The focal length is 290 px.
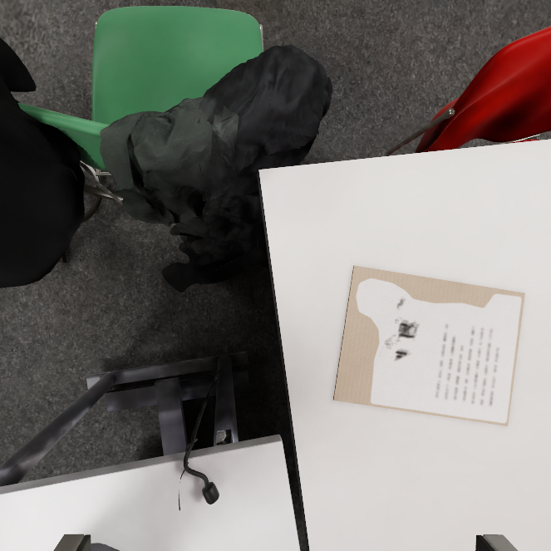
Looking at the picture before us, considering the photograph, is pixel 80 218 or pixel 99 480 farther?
pixel 80 218

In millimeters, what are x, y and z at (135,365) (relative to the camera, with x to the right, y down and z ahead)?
(-565, 361, 1102)

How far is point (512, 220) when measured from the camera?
1.773 ft

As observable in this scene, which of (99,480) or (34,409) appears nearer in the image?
(99,480)

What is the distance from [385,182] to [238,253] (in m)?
0.652

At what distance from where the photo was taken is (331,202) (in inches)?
19.32

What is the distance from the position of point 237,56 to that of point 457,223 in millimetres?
672

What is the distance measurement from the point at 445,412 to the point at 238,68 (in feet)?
2.118

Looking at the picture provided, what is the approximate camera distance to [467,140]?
82.5cm

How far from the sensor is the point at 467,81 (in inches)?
54.66

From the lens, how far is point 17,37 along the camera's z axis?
1081 millimetres

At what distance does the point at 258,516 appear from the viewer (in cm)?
42.9

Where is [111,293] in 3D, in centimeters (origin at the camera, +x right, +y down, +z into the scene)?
(-66.3, 7.6, 109.8)

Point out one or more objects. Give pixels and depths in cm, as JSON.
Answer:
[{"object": "cardboard sheet", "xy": [387, 346], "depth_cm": 49.1}, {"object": "dark grey garment", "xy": [170, 169], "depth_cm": 41.9}, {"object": "dark grey jacket", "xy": [282, 80], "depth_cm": 45.6}]

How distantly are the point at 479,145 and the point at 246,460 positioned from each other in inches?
61.25

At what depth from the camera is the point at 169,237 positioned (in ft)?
3.762

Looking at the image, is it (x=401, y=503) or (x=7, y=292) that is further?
(x=7, y=292)

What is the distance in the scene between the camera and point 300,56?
0.473 m
